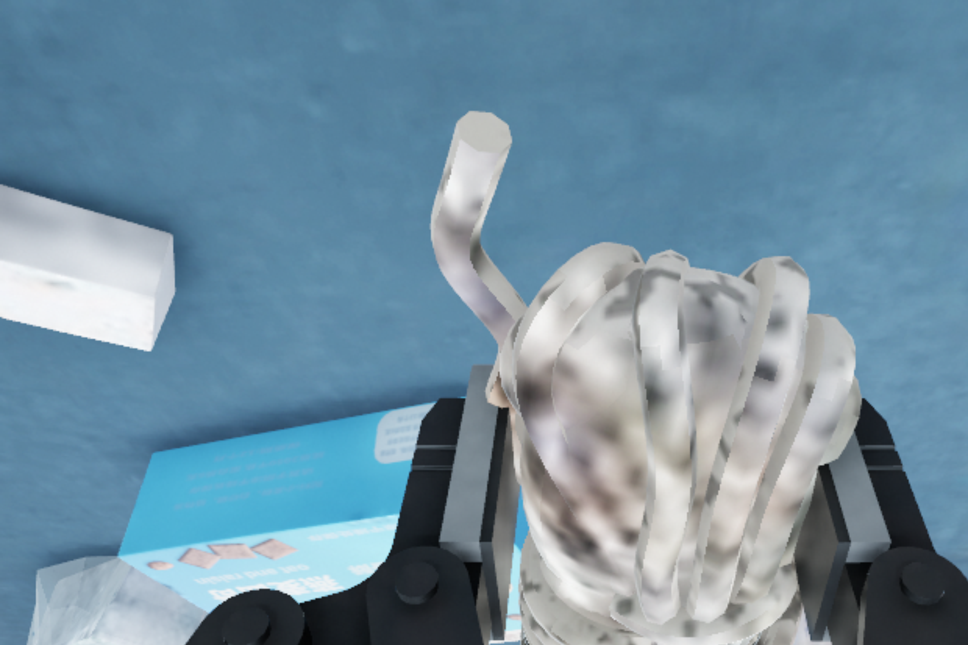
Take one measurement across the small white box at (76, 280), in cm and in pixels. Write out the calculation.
Physical size ≈ 4.0 cm
Endpoints: (64, 332), (94, 212)
Size in the image = √((94 - 64)² + (332 - 212)²) = 124 px
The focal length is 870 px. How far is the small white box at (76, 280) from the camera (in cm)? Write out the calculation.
Distance = focal length · physical size / size in the image = 870 · 4.0 / 124 = 28.1 cm
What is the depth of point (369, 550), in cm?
35.5
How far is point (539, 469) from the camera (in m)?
0.12
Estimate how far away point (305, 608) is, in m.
0.11
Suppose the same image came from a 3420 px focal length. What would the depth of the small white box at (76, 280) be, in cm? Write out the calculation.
Distance = focal length · physical size / size in the image = 3420 · 4.0 / 124 = 110.3 cm
